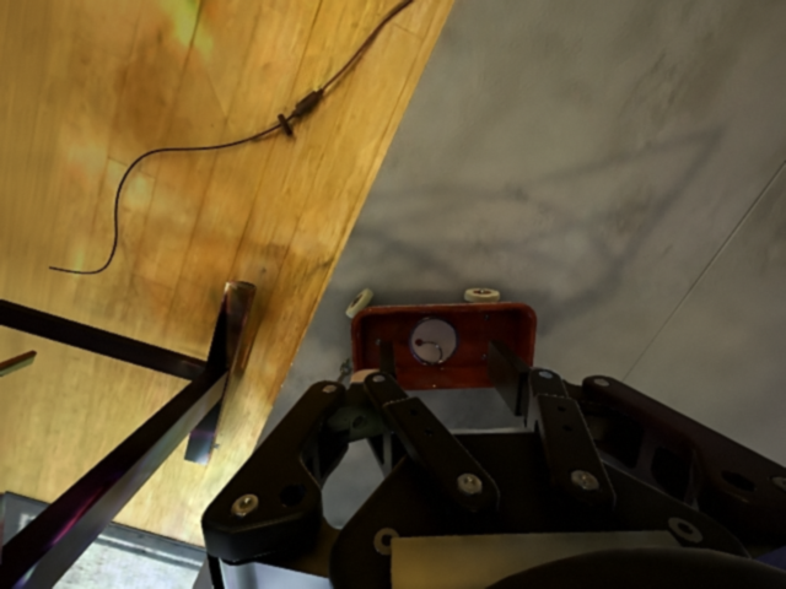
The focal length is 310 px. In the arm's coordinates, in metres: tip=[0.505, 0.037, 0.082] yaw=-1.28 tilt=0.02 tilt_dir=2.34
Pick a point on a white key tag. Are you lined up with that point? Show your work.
White key tag: at (447, 340)
Where the gripper would land: (435, 345)
Gap right in the picture ≈ 0.007 m
Gap up in the picture ≈ 0.003 m
Picture right, in the arm's axes = (cos(yaw), sin(yaw)) = (cos(-1.28), sin(-1.28)) = (0.287, -0.958)
Picture up, in the arm's axes = (-sin(yaw), cos(yaw)) = (0.958, 0.287)
Move = gap right · picture right + gap up · picture up = 0.007 · (0.287, -0.958) + 0.003 · (0.958, 0.287) = (0.005, -0.006) m
Goal = tip + move = (0.505, 0.037) + (0.005, -0.006) = (0.510, 0.031) m
Length of the move = √(0.005² + (-0.006)²) = 0.008 m
Lined up (within 0.02 m)? 0.008 < 0.02, so yes
